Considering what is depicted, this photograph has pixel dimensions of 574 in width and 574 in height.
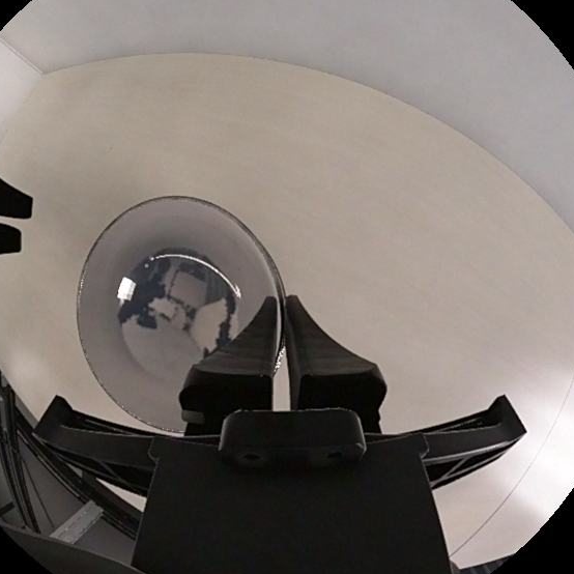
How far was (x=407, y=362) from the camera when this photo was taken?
0.771 feet

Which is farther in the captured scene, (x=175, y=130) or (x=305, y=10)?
(x=175, y=130)

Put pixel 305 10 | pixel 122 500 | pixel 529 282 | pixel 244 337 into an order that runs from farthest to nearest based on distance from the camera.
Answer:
pixel 122 500
pixel 529 282
pixel 305 10
pixel 244 337

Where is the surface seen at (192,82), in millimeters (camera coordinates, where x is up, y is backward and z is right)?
(286, -254, -128)

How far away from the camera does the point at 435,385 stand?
23.3 cm

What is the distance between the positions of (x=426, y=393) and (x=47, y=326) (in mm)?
516

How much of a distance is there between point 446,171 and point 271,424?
0.320 m

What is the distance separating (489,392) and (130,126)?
1.950ft

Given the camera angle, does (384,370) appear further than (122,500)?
No

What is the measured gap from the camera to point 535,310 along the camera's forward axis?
22.7 centimetres

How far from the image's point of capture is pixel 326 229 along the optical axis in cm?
24.2

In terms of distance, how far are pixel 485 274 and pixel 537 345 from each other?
0.155m

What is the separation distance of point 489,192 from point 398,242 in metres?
0.163

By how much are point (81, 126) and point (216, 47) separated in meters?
0.260

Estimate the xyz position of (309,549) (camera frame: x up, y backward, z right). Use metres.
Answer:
(-0.035, -0.021, 0.004)

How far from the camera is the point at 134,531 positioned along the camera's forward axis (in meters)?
0.249

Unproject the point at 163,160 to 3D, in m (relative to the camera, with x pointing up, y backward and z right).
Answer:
(0.152, -0.252, -0.147)

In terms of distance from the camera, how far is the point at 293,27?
0.600 ft

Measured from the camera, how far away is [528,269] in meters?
0.229

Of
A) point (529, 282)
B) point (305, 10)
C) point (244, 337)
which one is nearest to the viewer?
point (244, 337)

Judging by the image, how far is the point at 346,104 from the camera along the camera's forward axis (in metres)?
0.244

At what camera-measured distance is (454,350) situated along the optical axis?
0.233 meters
